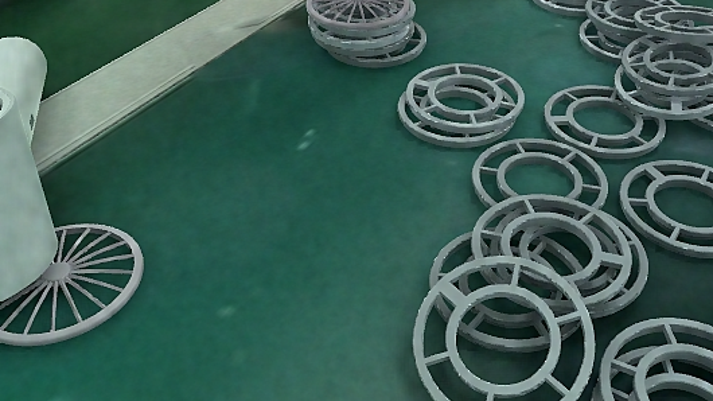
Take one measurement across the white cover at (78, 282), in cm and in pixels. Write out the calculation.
Actual span ≈ 4.9 cm
Endpoints: (34, 345), (117, 228)
Span in the image = √((117 - 34)² + (345 - 228)²) = 143 px
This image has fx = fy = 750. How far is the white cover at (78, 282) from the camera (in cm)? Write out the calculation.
Distance = focal length × actual span / span in the image = 750 × 4.9 / 143 = 25.7 cm
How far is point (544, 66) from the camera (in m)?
0.37
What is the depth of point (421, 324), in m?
0.22
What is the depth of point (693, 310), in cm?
24.4
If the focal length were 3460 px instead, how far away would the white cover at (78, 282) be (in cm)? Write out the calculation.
Distance = focal length × actual span / span in the image = 3460 × 4.9 / 143 = 118.6 cm
